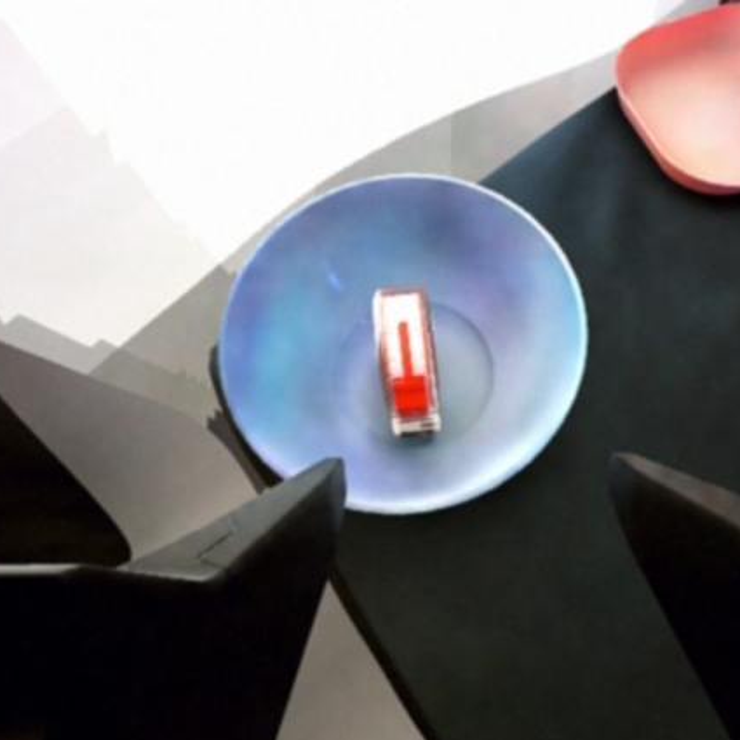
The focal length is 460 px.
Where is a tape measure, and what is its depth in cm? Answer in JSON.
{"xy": [404, 314], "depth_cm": 19.1}
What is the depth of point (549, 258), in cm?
19.8
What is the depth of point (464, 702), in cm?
20.5
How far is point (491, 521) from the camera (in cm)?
22.9
